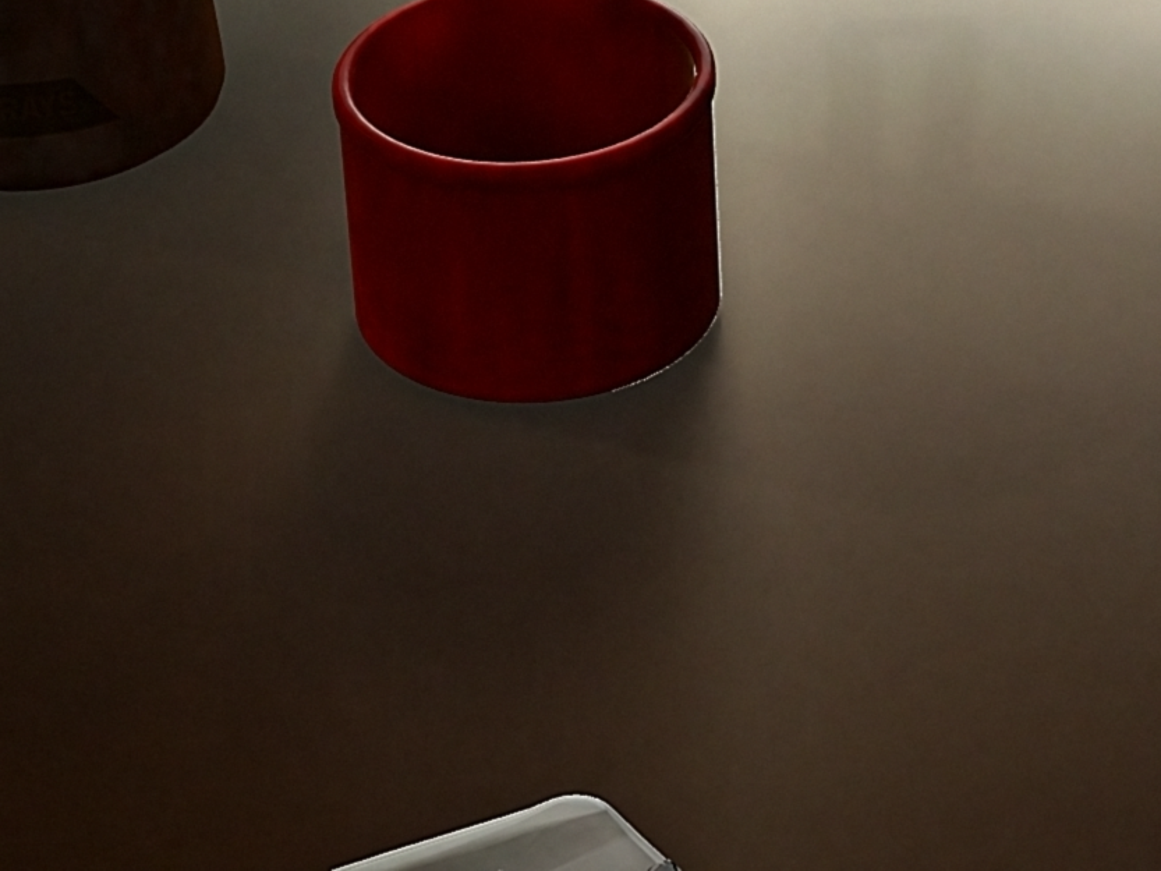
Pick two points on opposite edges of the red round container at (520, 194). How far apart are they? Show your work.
Actual span ~ 5.0 cm
Edge pixels: (331, 95), (713, 54)
Apparent span = sqrt((713 - 331)**2 + (95 - 54)**2) = 384 px
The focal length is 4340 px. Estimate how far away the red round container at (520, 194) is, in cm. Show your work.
Distance = focal length * actual span / apparent span = 4340 * 5.0 / 384 = 56.5 cm
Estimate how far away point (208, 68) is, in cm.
62.4
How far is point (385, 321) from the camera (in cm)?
56.9
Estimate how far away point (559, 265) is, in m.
0.554
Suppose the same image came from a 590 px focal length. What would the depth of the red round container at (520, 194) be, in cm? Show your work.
Distance = focal length * actual span / apparent span = 590 * 5.0 / 384 = 7.7 cm
